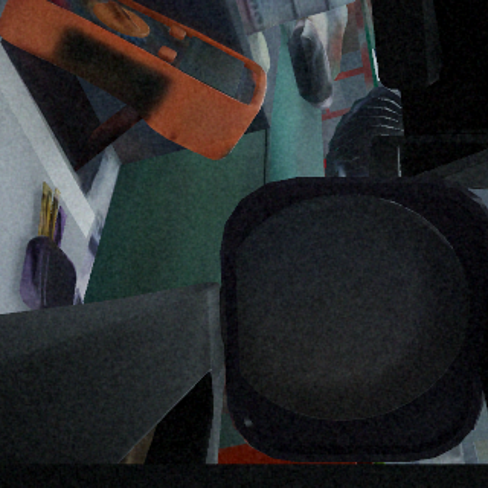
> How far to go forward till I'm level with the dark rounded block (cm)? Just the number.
32.4
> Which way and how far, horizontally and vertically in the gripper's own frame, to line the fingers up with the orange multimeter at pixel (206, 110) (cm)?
6.4 left and 5.2 down
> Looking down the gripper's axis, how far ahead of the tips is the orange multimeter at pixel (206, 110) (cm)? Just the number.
40.0
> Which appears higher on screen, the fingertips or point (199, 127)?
point (199, 127)
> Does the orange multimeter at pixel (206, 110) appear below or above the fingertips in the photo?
above
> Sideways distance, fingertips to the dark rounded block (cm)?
15.6 left
